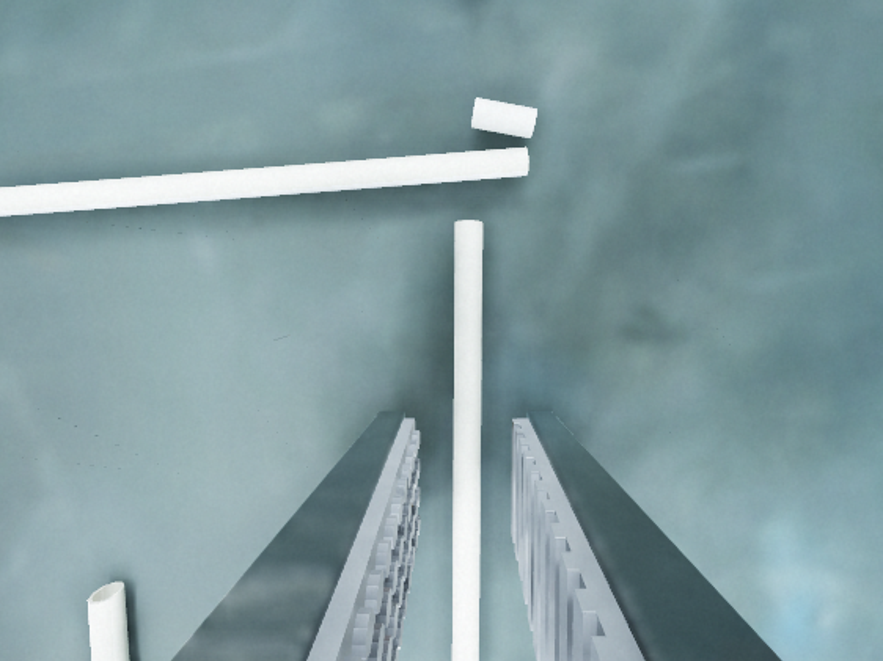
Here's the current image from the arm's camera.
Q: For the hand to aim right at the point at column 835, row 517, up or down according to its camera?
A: Go down to aim at the point at column 835, row 517.
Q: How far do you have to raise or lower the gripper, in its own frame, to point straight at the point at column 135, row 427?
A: Nudge it 6 mm up.
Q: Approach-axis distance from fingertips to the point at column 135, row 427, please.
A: 9 mm or so.
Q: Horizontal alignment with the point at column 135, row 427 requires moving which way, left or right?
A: Left, no doubt.
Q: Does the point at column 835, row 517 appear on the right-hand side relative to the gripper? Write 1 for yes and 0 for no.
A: 1
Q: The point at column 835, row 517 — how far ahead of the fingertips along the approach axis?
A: The point at column 835, row 517 is 10 mm ahead.
